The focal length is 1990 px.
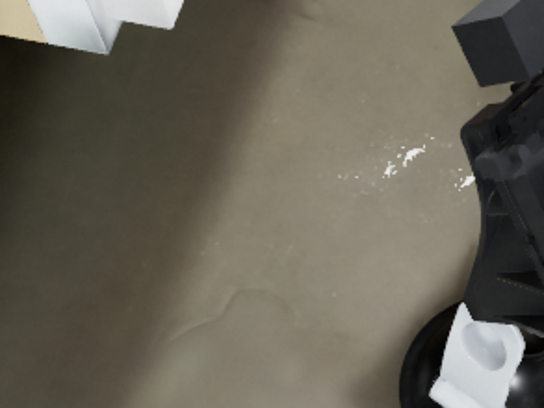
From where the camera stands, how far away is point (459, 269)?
3.220 feet

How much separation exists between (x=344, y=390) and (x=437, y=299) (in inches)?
2.56

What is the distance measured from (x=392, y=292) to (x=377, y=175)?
0.223 ft

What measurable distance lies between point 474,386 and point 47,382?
0.228 metres

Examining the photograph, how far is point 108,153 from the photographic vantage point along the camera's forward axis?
1.051m

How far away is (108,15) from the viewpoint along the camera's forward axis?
53.7 cm

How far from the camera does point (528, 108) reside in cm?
74.9

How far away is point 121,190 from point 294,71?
111mm

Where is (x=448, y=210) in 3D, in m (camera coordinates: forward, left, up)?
(0.999, -0.089, -0.003)

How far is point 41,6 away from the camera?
0.533m

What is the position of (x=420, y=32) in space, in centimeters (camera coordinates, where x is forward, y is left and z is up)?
(105.6, -7.9, 9.1)

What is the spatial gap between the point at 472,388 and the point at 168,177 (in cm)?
23.1

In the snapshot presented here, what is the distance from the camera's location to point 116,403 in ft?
3.203

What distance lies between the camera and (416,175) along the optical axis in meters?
1.013

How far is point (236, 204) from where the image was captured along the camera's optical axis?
1.022 metres

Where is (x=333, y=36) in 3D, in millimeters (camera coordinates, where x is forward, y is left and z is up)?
(1064, -33, 89)

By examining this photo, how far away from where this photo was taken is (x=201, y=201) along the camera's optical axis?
102.6 cm
